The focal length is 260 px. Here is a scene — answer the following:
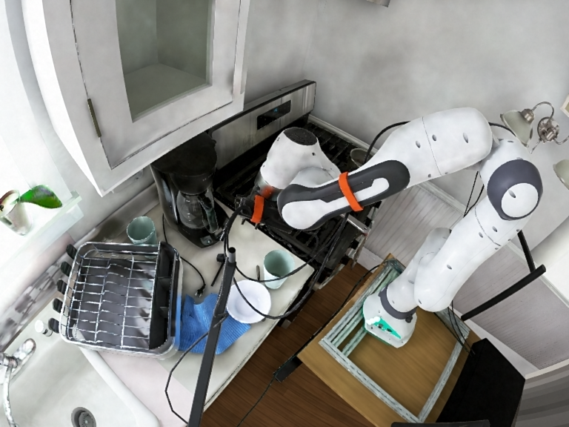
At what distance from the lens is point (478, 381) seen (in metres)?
0.634

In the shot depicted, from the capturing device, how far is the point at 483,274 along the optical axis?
52.79 inches

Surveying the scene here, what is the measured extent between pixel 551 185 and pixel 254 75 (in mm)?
1579

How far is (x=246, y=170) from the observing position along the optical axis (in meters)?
1.073

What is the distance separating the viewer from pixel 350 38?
3.529 feet

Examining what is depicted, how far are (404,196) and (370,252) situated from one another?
0.593 metres

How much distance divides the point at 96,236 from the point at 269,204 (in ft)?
2.119

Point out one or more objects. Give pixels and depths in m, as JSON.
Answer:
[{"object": "coffee equipment", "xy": [204, 206], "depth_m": 0.739}, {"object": "dish rack", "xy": [101, 313], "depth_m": 0.620}, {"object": "green cup", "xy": [141, 227], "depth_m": 0.747}, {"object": "potted orchid", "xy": [38, 196], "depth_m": 0.449}, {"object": "grate", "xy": [221, 187], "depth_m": 0.990}]

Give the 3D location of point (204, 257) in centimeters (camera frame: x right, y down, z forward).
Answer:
(-26.8, 14.8, 83.2)

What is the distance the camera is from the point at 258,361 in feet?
4.738

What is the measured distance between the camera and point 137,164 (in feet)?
1.296

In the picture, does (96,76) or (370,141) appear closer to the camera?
(96,76)

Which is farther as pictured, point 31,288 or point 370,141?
point 370,141

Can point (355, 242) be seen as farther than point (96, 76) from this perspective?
Yes

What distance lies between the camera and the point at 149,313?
66.4 centimetres

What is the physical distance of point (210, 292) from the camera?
0.761m

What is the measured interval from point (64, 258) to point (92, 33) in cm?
75.9

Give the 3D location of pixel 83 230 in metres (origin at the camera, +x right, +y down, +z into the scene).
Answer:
(-0.673, 0.058, 0.680)
